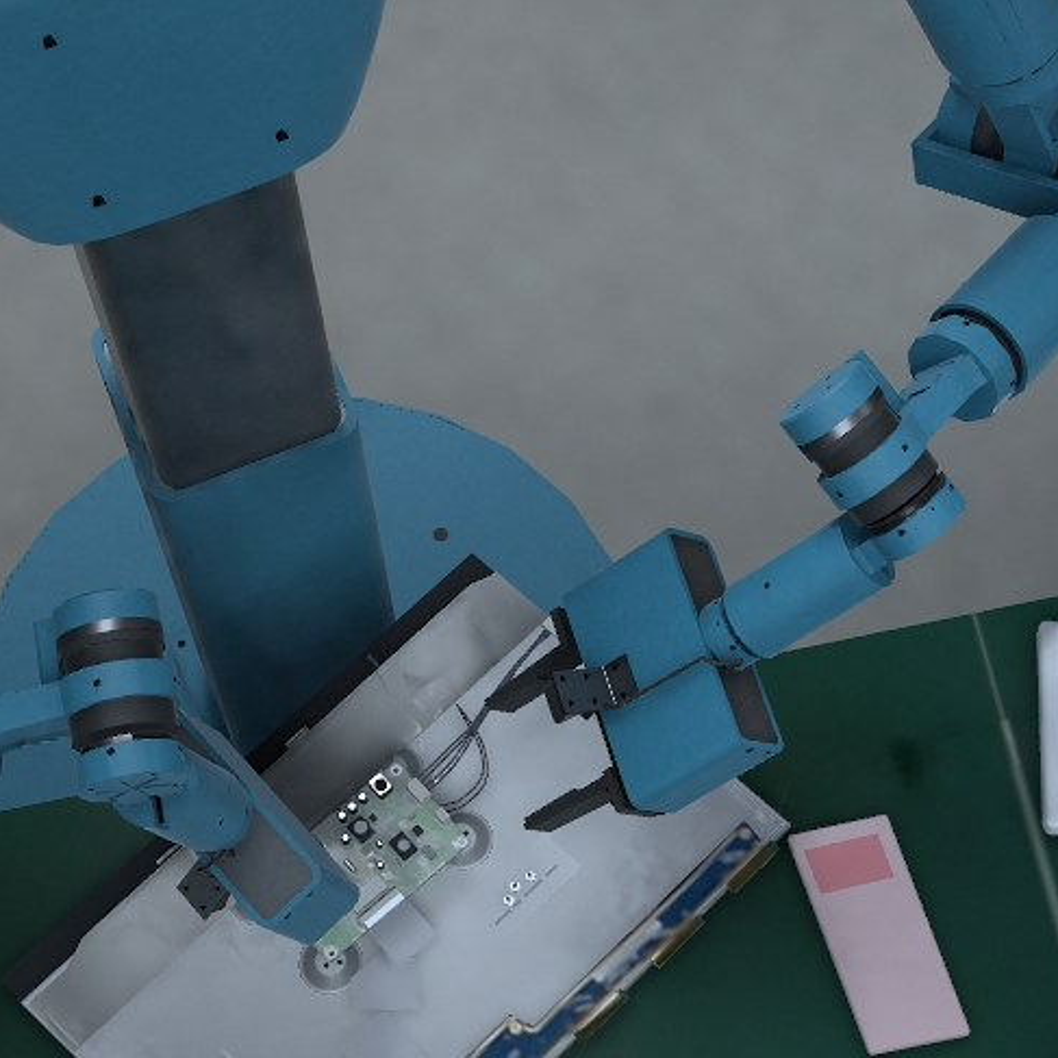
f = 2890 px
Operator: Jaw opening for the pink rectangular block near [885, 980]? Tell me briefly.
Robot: Something like 0.07 m.
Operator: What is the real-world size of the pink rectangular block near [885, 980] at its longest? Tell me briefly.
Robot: Estimated 0.15 m.
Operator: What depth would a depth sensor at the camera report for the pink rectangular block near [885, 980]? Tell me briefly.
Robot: Somewhere near 1.81 m.
